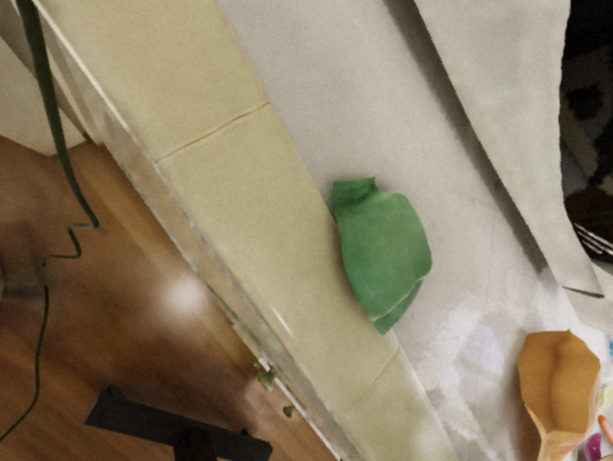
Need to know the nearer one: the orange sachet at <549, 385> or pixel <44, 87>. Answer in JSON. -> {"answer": "pixel <44, 87>"}
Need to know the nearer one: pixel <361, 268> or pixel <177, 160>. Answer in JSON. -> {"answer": "pixel <177, 160>"}
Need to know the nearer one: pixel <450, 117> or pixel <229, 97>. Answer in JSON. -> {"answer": "pixel <229, 97>"}
